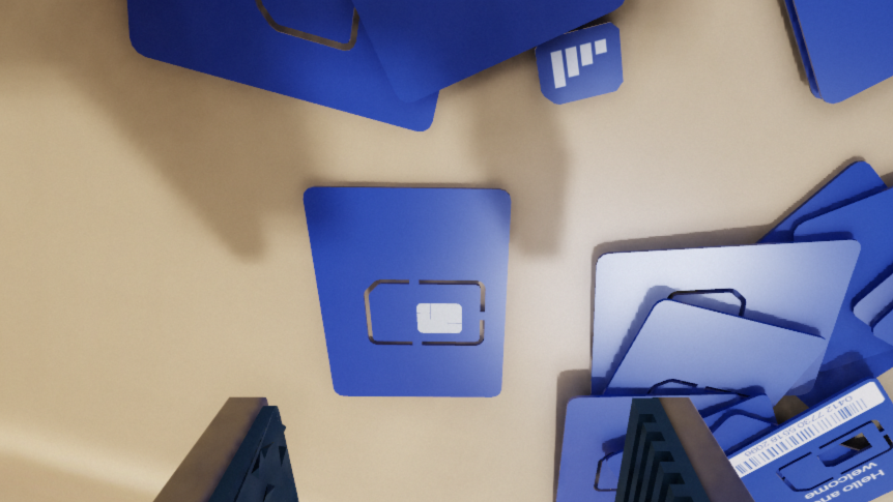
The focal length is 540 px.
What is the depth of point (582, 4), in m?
0.091
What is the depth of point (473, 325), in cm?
12.9
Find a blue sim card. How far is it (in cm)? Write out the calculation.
Location: (178, 37)
Endpoints: (127, 3), (386, 74)
Size in pixels = √((386 − 127)² + (74 − 3)²) = 269 px
Real size ≈ 4.6 cm
Distance = focal length × real size ÷ size in pixels = 540 × 4.6 ÷ 269 = 9.2 cm
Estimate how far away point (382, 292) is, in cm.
12.4
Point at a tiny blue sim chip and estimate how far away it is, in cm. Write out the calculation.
Location: (584, 51)
Endpoints: (538, 74), (621, 54)
Size in pixels = √((621 − 538)² + (74 − 54)²) = 85 px
Real size ≈ 1.5 cm
Distance = focal length × real size ÷ size in pixels = 540 × 1.5 ÷ 85 = 9.5 cm
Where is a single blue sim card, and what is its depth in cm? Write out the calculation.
Location: (377, 239)
Endpoints: (318, 290), (506, 292)
Size in pixels = √((506 − 318)² + (292 − 290)²) = 188 px
Real size ≈ 4.3 cm
Distance = focal length × real size ÷ size in pixels = 540 × 4.3 ÷ 188 = 12.4 cm
